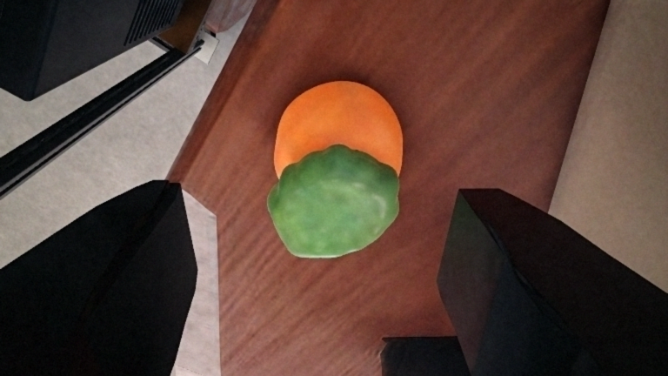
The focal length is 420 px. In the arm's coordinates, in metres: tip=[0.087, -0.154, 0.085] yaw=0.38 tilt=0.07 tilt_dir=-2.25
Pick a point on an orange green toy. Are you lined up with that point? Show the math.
Orange green toy: pixel (359, 174)
Where the gripper would land: (326, 171)
Gap right in the picture ≈ 0.007 m
Gap up in the picture ≈ -0.001 m
Picture right, in the arm's axes = (cos(yaw), sin(yaw)) = (cos(0.38), sin(0.38)) = (0.929, 0.371)
Picture up, in the arm's axes = (-sin(yaw), cos(yaw)) = (-0.371, 0.929)
Move = gap right * picture right + gap up * picture up = 0.007 * (0.929, 0.371) + (-0.001) * (-0.371, 0.929) = (0.007, 0.002) m
Goal = tip + move = (0.087, -0.154) + (0.007, 0.002) = (0.094, -0.152) m
Length of the move = sqrt(0.007^2 + 0.002^2) = 0.007 m
Lined up (within 0.02 m)? 0.007 < 0.02, so yes
